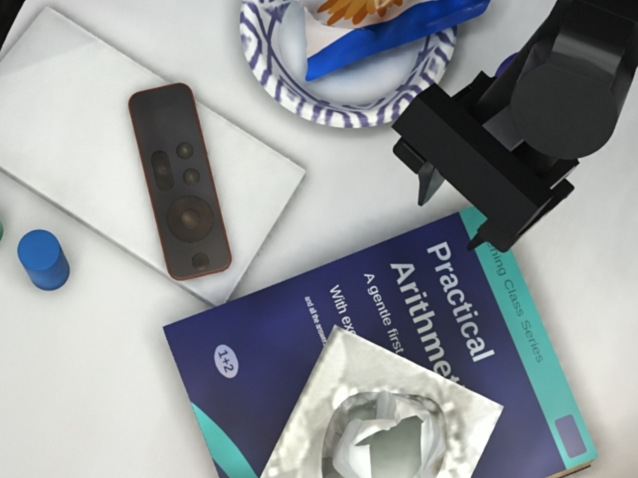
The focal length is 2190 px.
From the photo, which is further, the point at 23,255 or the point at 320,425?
the point at 23,255

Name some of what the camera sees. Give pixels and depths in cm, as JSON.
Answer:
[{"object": "tissue", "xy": [353, 461], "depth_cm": 125.8}, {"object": "blue block", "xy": [49, 271], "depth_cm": 147.0}, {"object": "black remote", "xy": [180, 153], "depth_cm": 152.2}]

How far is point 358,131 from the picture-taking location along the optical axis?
1.55 m

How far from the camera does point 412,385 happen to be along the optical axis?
133.2 centimetres

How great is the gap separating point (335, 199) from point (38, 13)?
253mm

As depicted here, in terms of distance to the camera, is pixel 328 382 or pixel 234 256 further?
pixel 234 256

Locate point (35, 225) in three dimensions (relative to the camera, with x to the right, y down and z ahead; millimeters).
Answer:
(-198, -9, 1531)

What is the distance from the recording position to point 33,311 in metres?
1.52

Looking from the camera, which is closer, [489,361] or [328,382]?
[328,382]

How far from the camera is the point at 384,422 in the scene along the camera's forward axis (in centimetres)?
123.8

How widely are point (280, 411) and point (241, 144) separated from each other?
0.20 meters

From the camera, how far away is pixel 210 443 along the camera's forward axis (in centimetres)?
145.0

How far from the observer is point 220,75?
1559 mm

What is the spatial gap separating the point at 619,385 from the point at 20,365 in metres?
0.41

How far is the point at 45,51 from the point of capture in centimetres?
154.9

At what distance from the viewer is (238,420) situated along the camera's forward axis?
1.45m

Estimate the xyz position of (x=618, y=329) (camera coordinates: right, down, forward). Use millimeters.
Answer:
(207, 63, 1513)

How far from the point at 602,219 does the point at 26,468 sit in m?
0.43
